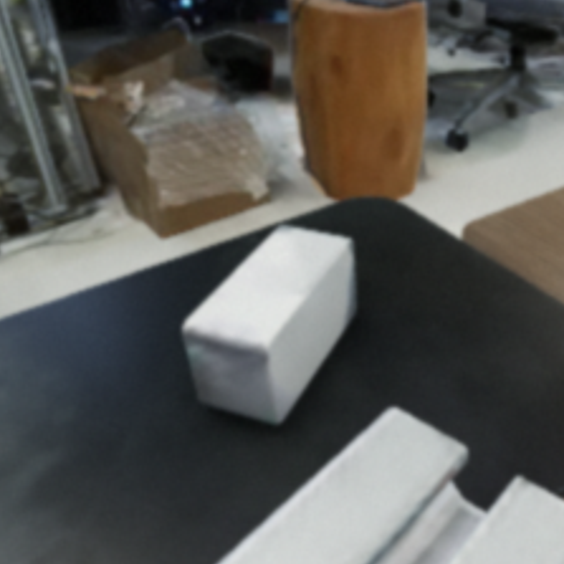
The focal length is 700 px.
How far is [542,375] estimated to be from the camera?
184 millimetres

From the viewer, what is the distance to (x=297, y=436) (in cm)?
17.7

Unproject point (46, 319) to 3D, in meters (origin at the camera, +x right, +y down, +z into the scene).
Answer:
(-0.069, 0.012, 0.230)

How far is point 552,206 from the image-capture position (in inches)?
12.87

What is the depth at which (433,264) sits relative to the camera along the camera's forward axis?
0.23 meters

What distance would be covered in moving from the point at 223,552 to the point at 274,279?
0.223 ft

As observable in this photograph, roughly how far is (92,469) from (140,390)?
27 mm

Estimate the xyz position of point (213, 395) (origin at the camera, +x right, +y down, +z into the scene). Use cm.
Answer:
(-1.6, 2.9, 18.3)

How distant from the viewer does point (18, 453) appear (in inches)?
7.28

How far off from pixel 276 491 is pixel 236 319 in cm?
4.2

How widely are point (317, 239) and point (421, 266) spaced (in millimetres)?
50

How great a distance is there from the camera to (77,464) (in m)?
0.18

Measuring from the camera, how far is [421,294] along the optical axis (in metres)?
0.22

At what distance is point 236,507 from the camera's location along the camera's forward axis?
162 mm
